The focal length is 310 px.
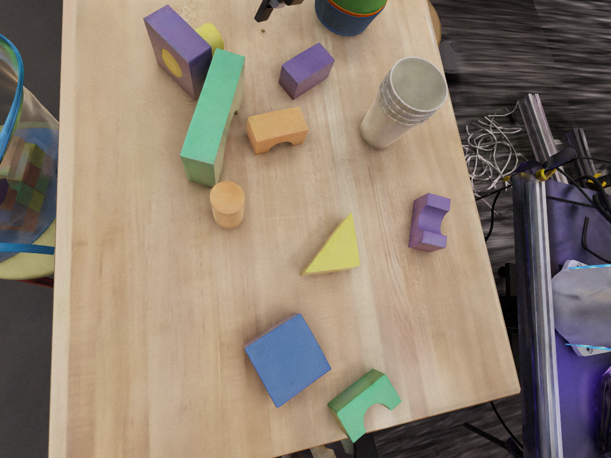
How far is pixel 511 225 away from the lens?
1.75 m

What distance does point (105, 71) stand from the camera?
42.6 centimetres

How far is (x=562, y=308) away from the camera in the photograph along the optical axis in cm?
59.2

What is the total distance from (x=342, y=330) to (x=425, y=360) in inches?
5.05

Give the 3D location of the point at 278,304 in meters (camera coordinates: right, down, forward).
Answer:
(-0.035, 0.099, 0.409)

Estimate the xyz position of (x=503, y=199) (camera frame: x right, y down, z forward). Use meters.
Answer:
(1.125, -0.167, 1.778)

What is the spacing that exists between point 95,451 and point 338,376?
0.28 metres

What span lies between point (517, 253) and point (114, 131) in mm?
767

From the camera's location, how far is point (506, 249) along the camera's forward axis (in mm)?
1705

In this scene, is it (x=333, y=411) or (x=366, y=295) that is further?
(x=366, y=295)

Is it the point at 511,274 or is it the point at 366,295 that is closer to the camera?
the point at 366,295

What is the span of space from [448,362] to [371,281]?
0.16 m

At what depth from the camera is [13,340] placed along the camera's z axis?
114.0 centimetres

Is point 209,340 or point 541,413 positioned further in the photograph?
point 541,413

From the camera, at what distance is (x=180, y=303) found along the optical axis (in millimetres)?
383

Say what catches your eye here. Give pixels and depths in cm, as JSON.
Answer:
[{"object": "purple rectangular block", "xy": [296, 78], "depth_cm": 44.6}, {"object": "purple curved block", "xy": [429, 213], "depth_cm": 46.1}, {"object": "small green arch block", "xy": [366, 389], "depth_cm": 37.4}, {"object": "blue block", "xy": [294, 356], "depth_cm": 36.3}, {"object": "white cup", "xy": [416, 86], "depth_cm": 43.2}, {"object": "large green arch block", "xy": [213, 118], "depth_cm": 36.4}]

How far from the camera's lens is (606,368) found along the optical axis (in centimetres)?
62.9

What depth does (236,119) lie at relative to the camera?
1.488 feet
